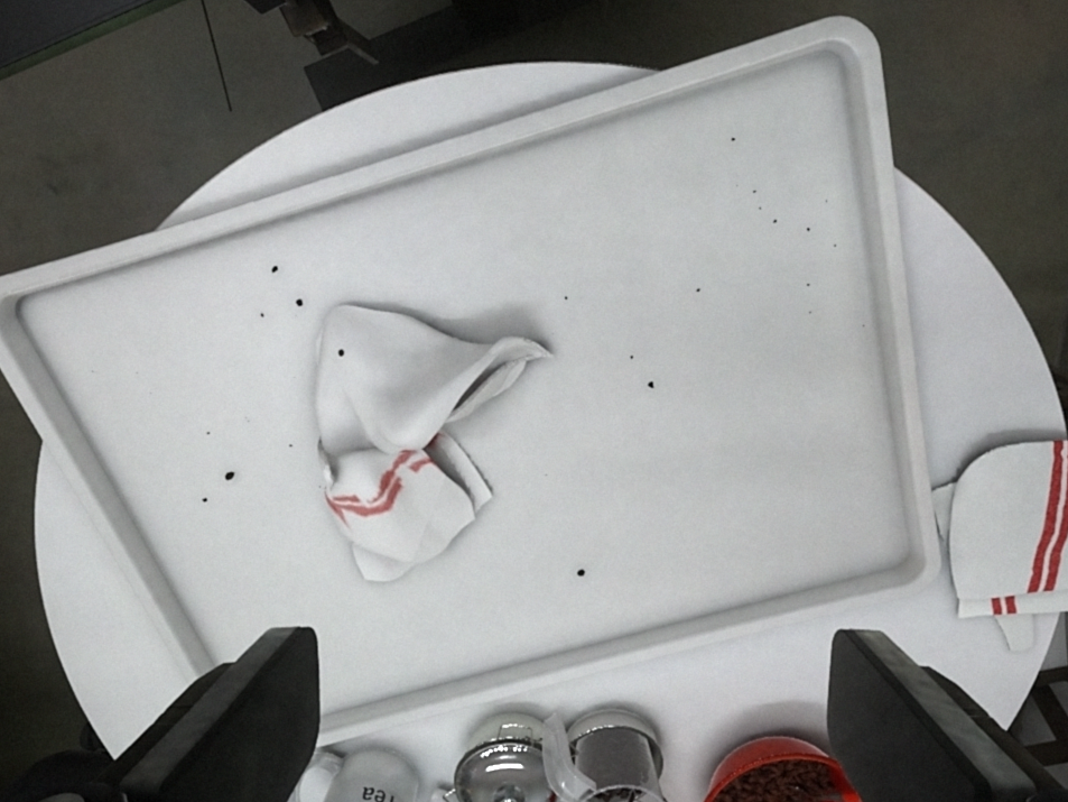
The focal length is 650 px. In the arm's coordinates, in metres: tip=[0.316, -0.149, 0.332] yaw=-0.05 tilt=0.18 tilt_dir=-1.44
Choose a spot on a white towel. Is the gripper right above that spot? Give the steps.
White towel: at (361, 450)
Spot straight below the gripper: (554, 296)
Gap right in the picture ≈ -0.139 m
Gap up in the picture ≈ -0.099 m
Picture right, in the arm's axes = (cos(yaw), sin(yaw)) = (cos(-0.05), sin(-0.05)) = (0.999, -0.050)
Picture up, in the arm's axes = (-sin(yaw), cos(yaw)) = (0.050, 0.999)
Move = gap right × picture right + gap up × picture up = -0.139 × (0.999, -0.050) + (-0.099) × (0.050, 0.999) = (-0.144, -0.092) m
New position = tip + move = (0.316, -0.149) + (-0.144, -0.092) = (0.172, -0.241) m
Distance to move = √((-0.144)² + (-0.092)²) = 0.171 m
Lined up (within 0.02 m)? 0.171 ≥ 0.02, so no
